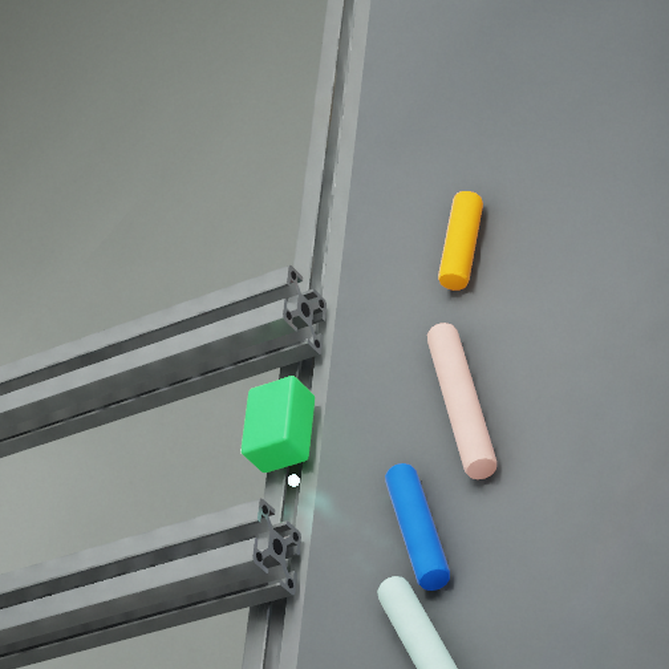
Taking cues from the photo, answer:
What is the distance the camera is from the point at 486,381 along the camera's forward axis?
0.89 m

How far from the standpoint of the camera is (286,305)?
94.3 cm

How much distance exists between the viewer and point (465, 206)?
93.9 cm

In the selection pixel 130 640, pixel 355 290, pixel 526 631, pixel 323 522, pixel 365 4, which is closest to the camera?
pixel 526 631

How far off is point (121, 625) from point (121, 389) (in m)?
0.13

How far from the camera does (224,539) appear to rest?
0.89m

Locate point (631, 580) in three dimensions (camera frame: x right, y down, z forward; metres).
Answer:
(0.106, 0.088, 0.794)

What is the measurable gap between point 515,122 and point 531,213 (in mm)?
57

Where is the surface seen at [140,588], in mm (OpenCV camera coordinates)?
(-78, 102, 893)

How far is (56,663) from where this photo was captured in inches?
83.05

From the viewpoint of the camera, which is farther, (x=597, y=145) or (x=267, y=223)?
(x=267, y=223)

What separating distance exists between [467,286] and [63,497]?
1.37 m

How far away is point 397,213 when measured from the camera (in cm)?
98.2

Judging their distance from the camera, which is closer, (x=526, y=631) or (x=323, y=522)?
(x=526, y=631)

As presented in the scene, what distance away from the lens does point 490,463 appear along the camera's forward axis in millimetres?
854

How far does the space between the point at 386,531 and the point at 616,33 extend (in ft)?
0.82

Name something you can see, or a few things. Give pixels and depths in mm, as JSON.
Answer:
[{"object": "blue cylinder", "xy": [404, 495], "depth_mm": 863}]

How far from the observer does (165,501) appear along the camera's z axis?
2.15 meters
